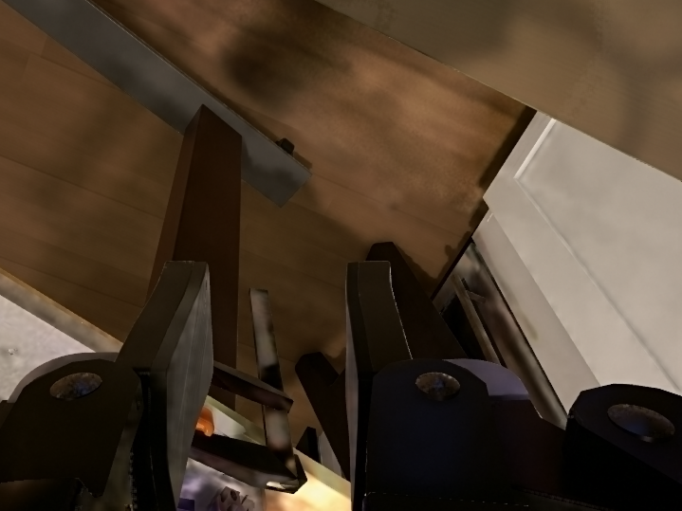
Work out how much the end effector should move sideways and vertically to point at point (x=558, y=86). (Unit: millimetres) Tell me briefly.
Answer:
Translate 118 mm to the right and 1 mm up.
Point (x=585, y=22) within 500 mm of the fingers' ends? (Y/N)
Answer:
Y.
Where along the depth axis is point (x=558, y=86), counting from the camera, in millimetres? Tell me briefly.
Answer:
Maybe 354 mm.
From the wrist camera, does point (x=633, y=51) show up left or right of the gripper? Tell me briefly.
Answer:
Should be right.
How far should the end effector advance along its axis to be level with point (x=633, y=51), in millimetres? Tell me briefly.
Answer:
244 mm along the approach axis.
I'd like to know the vertical offset, gripper frame, from my fingers' line to point (x=633, y=51). (Unit: millimetres) Tell me briefly.
Answer:
17 mm up.
